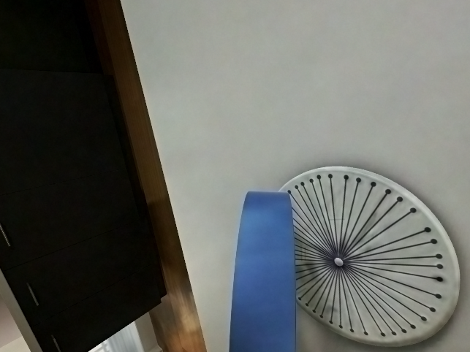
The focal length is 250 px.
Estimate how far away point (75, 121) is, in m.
1.550
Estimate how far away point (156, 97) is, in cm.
20.8
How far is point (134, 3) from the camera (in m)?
0.188
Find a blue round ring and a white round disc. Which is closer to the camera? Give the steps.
Blue round ring: at (275, 279), depth ≈ 7.1 cm
White round disc: at (370, 227), depth ≈ 11.9 cm
Depths: 7.1 < 11.9
Answer: blue round ring
